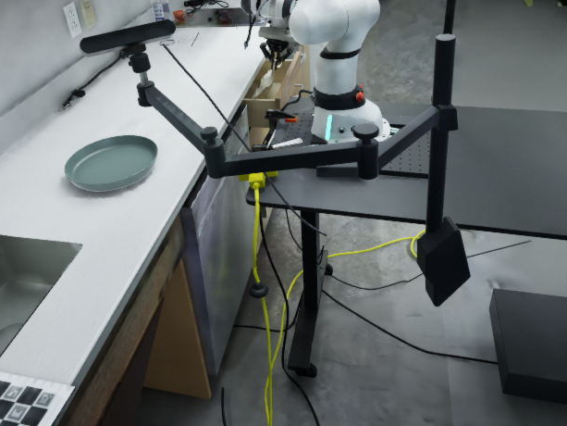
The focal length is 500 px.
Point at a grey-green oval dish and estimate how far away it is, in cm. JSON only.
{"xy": [122, 156], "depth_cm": 141.5}
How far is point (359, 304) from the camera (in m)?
1.994
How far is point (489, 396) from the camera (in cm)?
162.2
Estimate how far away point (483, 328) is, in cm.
184.2
